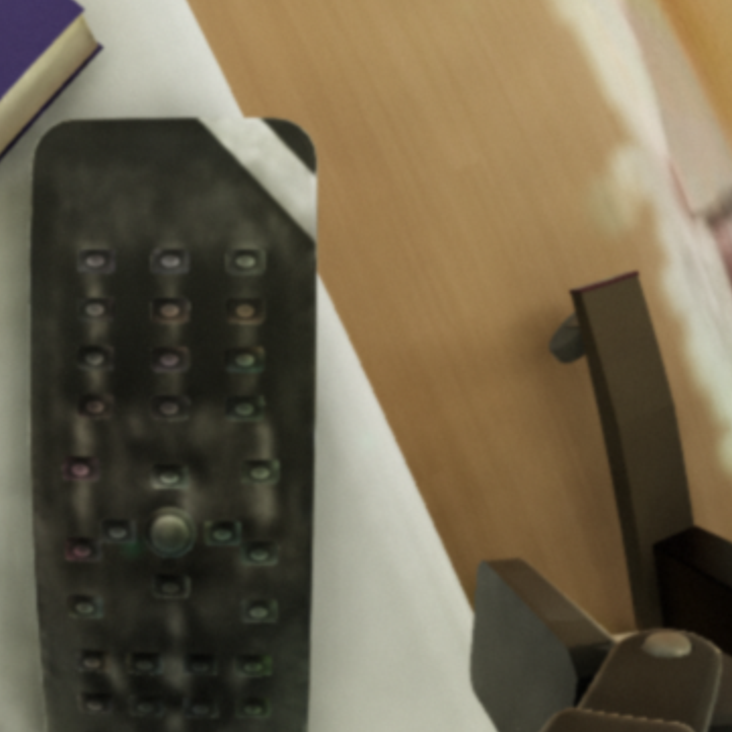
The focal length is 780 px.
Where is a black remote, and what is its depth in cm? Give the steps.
Pixel: (222, 611)
Opposite edges: (30, 473), (314, 473)
Span in pixels = 314 - 30 = 284 px
Actual span ≈ 5.4 cm
Depth = focal length × actual span / span in pixels = 780 × 5.4 / 284 = 14.8 cm
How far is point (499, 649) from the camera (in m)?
0.094
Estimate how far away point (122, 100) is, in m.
0.168
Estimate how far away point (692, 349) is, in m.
0.802
